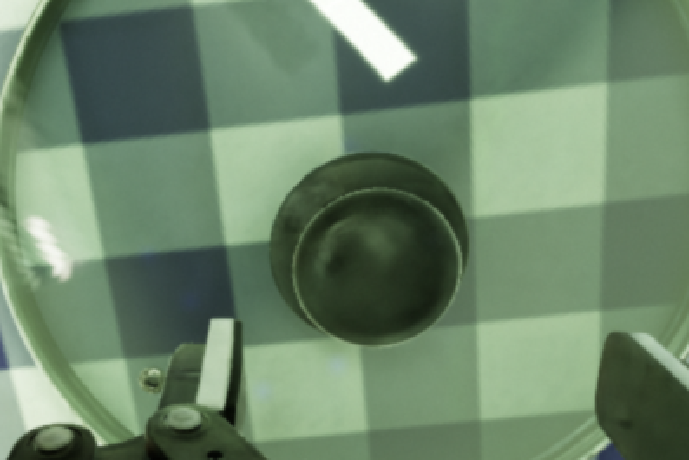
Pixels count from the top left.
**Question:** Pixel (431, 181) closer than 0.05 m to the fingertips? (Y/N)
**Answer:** N

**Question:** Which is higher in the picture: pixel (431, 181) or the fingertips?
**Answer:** pixel (431, 181)

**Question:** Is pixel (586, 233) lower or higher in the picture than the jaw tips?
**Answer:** higher

